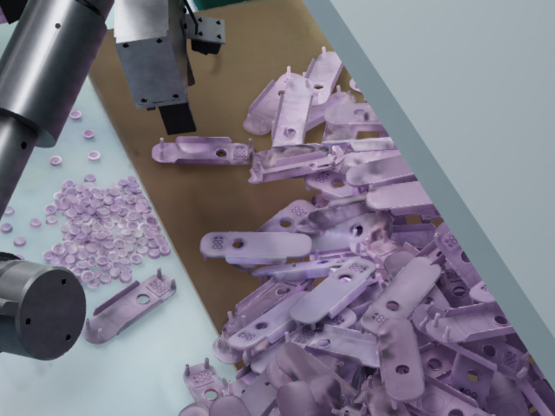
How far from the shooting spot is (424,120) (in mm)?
528

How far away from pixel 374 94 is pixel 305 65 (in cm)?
101.3

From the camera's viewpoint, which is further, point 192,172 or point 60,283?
point 192,172

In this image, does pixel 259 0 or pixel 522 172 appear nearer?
pixel 522 172

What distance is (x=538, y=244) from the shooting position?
48.9 cm

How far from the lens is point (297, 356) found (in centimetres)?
118.3

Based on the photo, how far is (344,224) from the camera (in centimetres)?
134.9

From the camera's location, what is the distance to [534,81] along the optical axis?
1.787ft

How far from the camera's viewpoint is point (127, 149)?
4.811 ft

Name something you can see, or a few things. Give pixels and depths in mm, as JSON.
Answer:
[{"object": "pink plastic casing", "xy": [199, 151], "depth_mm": 1465}, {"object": "pink button", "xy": [79, 216], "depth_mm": 1405}]

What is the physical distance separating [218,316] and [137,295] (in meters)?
0.07

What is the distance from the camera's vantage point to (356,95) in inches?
60.32

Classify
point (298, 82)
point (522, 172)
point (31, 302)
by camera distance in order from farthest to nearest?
point (298, 82) > point (31, 302) > point (522, 172)

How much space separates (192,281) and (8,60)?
330 mm

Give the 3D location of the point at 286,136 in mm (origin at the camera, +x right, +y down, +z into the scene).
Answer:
(8, -67, 1473)

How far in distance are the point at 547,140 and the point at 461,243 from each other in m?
0.05

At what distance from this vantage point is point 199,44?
134.9 cm

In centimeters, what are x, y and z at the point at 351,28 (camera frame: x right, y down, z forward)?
(2.6, -6.4, 56.2)
